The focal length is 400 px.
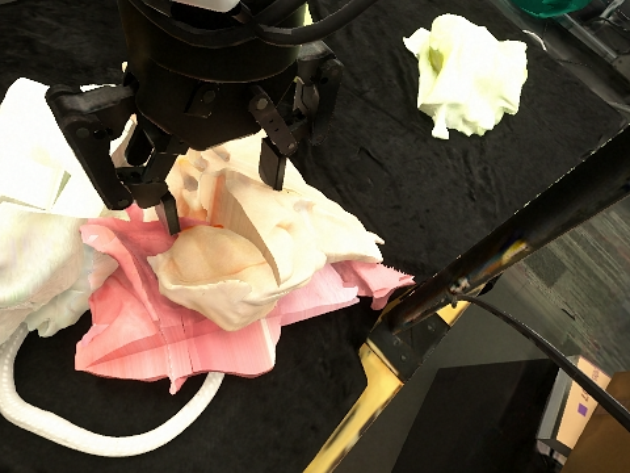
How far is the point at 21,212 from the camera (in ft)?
0.761

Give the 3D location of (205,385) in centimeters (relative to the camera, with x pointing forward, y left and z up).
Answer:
(33.4, 8.8, -12.1)

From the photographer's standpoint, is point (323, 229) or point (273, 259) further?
point (323, 229)

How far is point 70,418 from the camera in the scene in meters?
0.317

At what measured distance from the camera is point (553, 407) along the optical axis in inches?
30.06

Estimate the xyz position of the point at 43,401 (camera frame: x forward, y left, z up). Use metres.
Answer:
(0.318, 0.201, -0.123)

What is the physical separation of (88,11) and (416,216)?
18.10 inches

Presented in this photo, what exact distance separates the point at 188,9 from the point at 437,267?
1.185 ft

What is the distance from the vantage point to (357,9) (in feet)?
0.385

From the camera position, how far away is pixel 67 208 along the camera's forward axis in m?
0.285

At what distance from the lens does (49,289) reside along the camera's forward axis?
11.21 inches

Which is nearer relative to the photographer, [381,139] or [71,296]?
[71,296]

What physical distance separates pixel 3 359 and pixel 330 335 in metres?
0.250

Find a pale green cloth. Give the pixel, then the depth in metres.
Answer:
(477, 68), 0.503 metres

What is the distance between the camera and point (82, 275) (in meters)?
0.296

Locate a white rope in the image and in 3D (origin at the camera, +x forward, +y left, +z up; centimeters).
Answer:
(79,436), at (29.9, 16.5, -14.1)

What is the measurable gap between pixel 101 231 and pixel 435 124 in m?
0.420

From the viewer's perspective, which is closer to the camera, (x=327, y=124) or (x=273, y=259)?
(x=273, y=259)

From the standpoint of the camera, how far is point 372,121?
1.696ft
